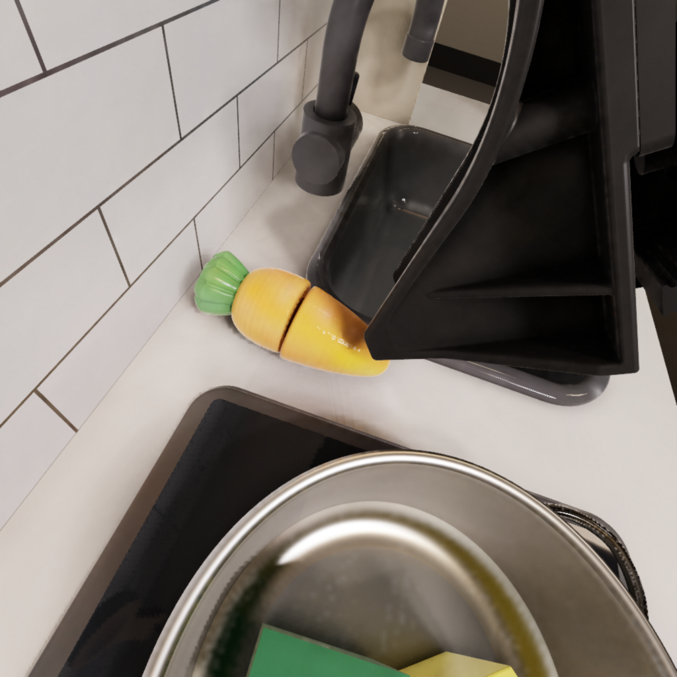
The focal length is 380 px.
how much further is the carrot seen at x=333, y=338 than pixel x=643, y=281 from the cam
52 millimeters

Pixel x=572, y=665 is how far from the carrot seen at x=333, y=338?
129 millimeters

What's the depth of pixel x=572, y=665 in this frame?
113 millimeters

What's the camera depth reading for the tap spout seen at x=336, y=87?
218 millimeters

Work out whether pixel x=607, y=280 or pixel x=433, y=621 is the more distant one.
pixel x=433, y=621

